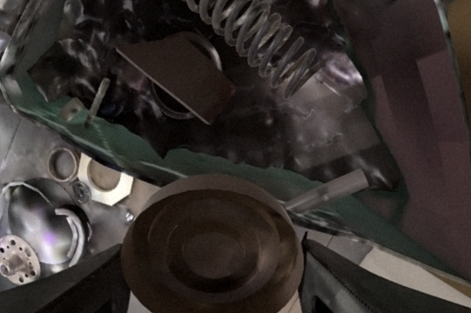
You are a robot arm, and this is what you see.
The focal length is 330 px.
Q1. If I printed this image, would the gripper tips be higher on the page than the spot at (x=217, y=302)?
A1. Yes.

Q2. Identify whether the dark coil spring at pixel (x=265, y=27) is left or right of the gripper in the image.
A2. Confirmed: right.

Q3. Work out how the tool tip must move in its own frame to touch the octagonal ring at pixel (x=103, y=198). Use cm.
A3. It's 17.9 cm to the left, 16.3 cm down and 33.4 cm forward in the gripper's frame.

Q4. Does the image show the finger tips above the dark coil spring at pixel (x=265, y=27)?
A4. No.

